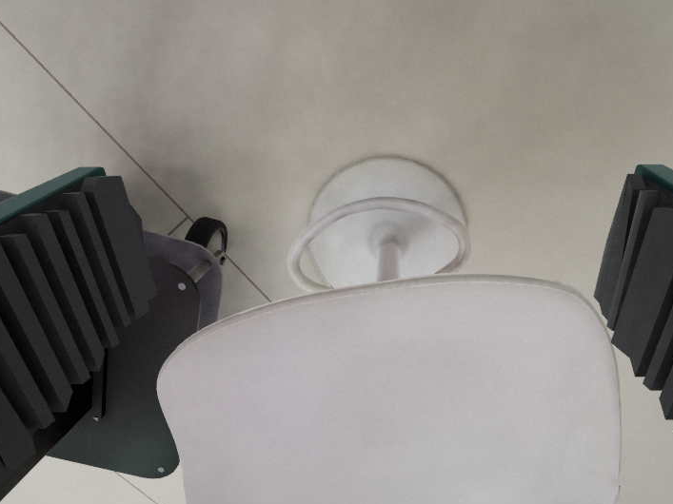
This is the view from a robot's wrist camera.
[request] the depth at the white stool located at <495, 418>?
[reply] ~0.387 m.
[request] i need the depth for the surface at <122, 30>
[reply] ~1.034 m.
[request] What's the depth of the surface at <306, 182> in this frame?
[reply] ~1.080 m.
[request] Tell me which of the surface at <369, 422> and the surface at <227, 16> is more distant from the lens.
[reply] The surface at <227, 16>.
